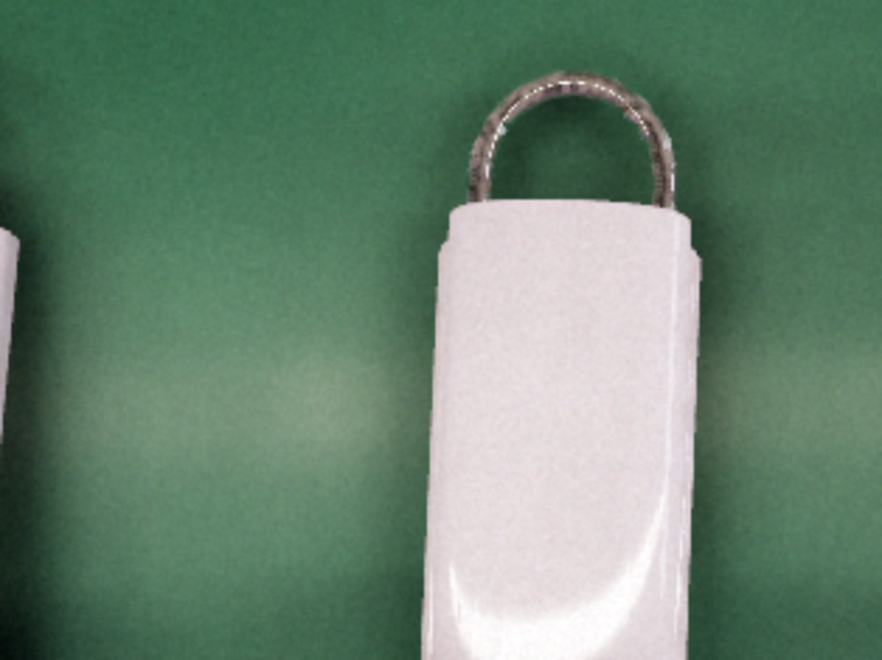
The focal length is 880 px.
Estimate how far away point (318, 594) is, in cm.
15.7
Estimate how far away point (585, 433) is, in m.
0.122
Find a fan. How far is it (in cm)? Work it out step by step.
Location: (554, 543)
Edge pixels: (427, 512), (690, 523)
Span in the image = √((690 - 427)² + (523 - 512)²) = 263 px
Actual span ≈ 3.9 cm
Depth = focal length · actual span / span in the image = 880 · 3.9 / 263 = 13.0 cm
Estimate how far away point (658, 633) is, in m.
0.124
